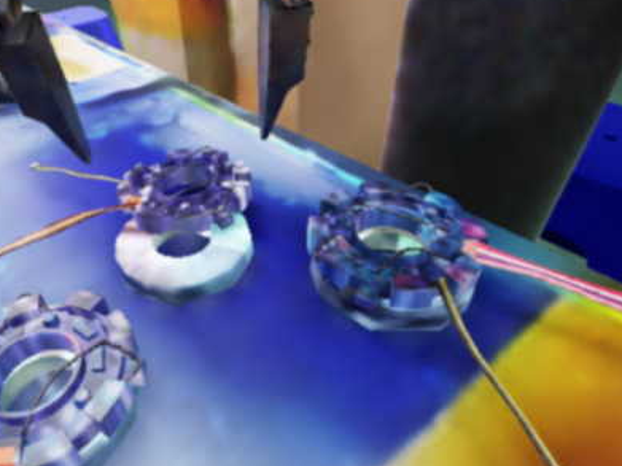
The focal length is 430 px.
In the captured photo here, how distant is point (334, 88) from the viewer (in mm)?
1071

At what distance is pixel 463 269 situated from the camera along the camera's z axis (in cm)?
15.9

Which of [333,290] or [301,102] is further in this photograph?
[301,102]

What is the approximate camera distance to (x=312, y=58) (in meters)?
0.961

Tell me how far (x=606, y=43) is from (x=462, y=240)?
0.170 metres

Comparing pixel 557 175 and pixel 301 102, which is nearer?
pixel 557 175

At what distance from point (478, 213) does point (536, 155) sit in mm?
51

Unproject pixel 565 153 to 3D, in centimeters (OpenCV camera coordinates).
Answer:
(15.2, -5.0, 31.3)

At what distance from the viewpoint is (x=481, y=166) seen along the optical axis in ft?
1.015

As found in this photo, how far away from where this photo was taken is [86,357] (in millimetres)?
125

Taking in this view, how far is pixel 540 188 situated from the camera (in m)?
0.325

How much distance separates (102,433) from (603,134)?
891 millimetres

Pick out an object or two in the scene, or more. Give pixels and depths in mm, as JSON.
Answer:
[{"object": "faceted ring", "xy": [382, 307], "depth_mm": 158}]

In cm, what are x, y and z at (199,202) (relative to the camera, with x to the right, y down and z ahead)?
(-5.3, -1.4, 18.9)

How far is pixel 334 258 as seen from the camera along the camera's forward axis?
16.0 centimetres

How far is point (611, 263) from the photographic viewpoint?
74.0 cm

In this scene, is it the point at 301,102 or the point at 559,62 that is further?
the point at 301,102

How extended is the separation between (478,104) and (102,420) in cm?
26.7
